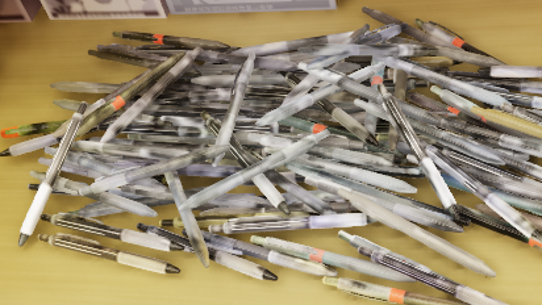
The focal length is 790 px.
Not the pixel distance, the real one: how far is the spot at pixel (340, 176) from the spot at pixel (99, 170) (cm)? 22.5 centimetres
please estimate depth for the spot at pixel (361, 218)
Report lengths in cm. 63.4 centimetres
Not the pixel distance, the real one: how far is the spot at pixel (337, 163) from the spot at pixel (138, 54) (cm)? 29.4 centimetres
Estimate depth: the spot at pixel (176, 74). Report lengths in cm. 78.9 centimetres
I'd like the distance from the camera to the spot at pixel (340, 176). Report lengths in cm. 66.6 centimetres
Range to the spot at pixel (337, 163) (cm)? 66.9 centimetres
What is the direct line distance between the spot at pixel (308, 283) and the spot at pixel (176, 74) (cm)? 27.2 centimetres
